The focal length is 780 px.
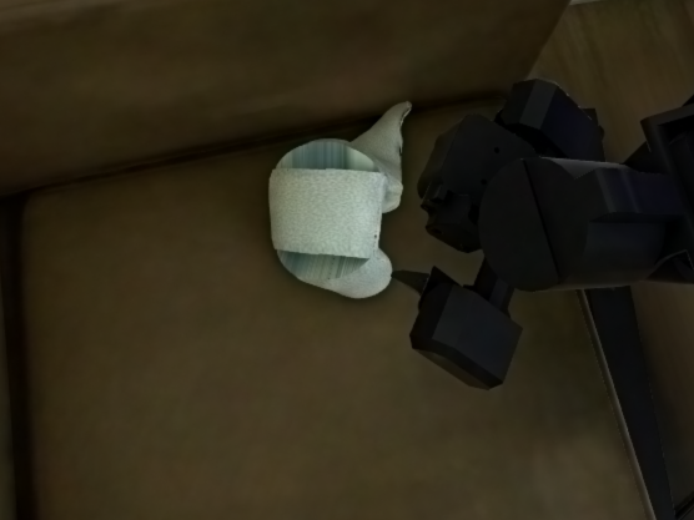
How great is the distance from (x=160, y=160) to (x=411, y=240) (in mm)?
263

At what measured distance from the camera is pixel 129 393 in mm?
665

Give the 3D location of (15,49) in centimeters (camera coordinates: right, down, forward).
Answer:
(-22.9, -14.6, 51.8)

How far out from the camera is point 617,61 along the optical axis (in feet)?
4.24

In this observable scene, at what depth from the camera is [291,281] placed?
68.4cm

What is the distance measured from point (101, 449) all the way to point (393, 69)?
1.333ft

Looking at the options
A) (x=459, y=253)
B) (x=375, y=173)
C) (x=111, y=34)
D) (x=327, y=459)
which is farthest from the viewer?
(x=459, y=253)

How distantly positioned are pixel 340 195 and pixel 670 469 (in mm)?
778

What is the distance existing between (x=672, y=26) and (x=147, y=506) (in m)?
1.15

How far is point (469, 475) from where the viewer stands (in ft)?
2.10

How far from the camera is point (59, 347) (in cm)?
68.3

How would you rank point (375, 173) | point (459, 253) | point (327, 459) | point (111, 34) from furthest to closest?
point (459, 253) → point (327, 459) → point (375, 173) → point (111, 34)

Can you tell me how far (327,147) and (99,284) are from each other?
0.24 m

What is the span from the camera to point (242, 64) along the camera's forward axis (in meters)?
0.60

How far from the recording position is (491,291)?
448 millimetres

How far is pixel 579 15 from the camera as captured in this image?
1313mm

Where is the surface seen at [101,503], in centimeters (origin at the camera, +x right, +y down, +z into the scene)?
(-20.1, 19.7, 64.7)

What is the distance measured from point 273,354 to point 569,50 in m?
0.88

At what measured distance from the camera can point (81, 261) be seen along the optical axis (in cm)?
70.5

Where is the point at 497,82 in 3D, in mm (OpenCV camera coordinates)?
(144, -171, 738)

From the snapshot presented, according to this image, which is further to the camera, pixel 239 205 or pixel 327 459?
pixel 239 205

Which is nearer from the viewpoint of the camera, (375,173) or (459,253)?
(375,173)
